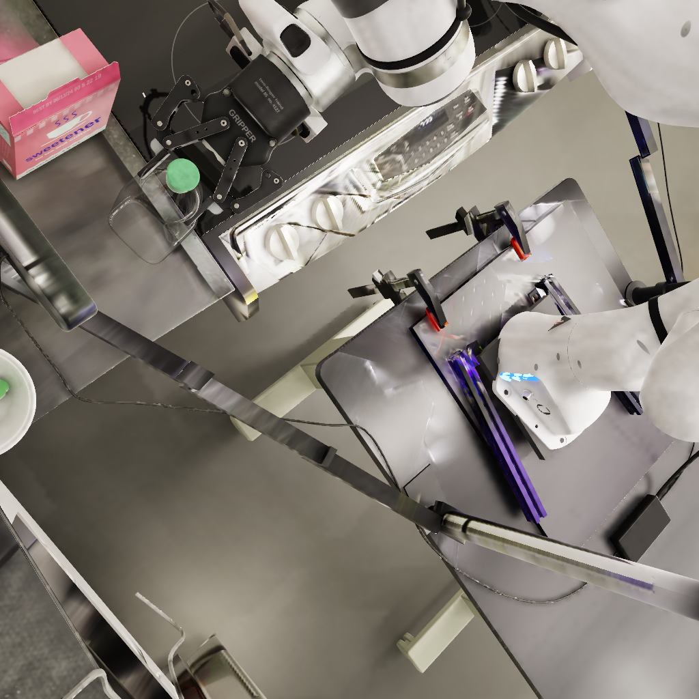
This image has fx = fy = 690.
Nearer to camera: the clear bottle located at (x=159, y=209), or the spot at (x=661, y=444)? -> the clear bottle located at (x=159, y=209)
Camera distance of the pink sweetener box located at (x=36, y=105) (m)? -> 0.656m
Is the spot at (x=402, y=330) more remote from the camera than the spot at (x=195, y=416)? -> no
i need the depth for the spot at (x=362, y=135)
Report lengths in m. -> 0.998m
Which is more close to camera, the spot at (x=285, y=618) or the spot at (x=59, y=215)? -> the spot at (x=59, y=215)
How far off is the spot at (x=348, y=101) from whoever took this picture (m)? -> 0.991m
